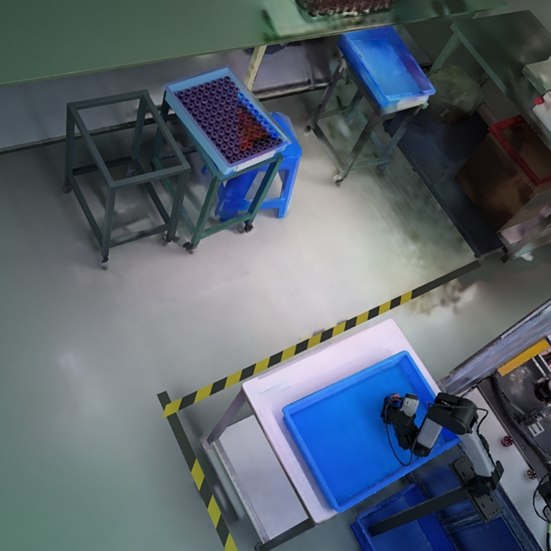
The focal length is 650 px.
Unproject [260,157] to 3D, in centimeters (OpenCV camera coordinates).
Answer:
(-6.4, -51.5, 282.6)

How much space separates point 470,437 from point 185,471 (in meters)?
1.278

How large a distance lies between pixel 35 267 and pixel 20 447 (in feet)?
2.713

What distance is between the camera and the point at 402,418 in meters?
2.119

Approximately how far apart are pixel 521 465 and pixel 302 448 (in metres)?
0.782

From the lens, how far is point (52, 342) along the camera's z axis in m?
2.812

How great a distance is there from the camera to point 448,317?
351.7 centimetres

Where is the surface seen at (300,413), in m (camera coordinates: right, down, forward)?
(0.085, 0.473, 2.222)

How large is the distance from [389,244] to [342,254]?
313 millimetres

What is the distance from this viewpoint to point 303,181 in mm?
3707

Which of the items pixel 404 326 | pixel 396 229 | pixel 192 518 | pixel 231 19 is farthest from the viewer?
pixel 396 229

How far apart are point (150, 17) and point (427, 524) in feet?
8.374

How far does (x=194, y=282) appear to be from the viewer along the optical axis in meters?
3.168

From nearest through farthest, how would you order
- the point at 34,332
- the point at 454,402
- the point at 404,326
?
the point at 454,402
the point at 34,332
the point at 404,326

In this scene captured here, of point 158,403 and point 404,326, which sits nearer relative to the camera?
point 158,403

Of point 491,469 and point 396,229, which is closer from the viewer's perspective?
point 491,469

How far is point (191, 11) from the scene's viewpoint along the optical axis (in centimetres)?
300.2

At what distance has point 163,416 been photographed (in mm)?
2791

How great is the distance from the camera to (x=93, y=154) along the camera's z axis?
8.644 ft

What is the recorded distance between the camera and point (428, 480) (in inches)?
108.34

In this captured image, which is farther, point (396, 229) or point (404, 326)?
point (396, 229)

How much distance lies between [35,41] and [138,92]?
459 mm

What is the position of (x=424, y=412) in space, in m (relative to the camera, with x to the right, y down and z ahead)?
(0.543, 0.501, 2.366)
